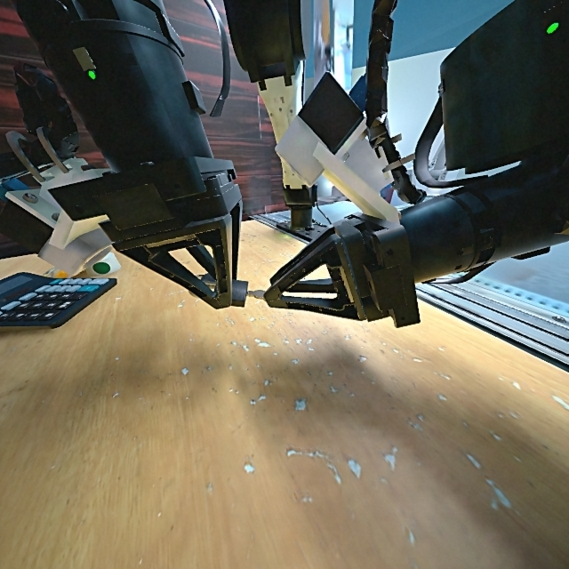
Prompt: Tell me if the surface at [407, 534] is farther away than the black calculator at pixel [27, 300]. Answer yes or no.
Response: no

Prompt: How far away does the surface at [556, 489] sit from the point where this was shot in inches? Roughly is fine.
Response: around 4 inches

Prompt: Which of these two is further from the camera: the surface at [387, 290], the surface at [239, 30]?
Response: the surface at [239, 30]

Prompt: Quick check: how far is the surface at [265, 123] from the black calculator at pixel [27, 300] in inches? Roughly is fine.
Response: around 30 inches

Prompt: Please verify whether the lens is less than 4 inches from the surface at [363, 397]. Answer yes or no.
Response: no

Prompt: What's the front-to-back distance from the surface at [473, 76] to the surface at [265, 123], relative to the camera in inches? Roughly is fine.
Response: around 22 inches

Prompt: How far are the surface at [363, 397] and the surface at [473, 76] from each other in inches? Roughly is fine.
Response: around 8 inches

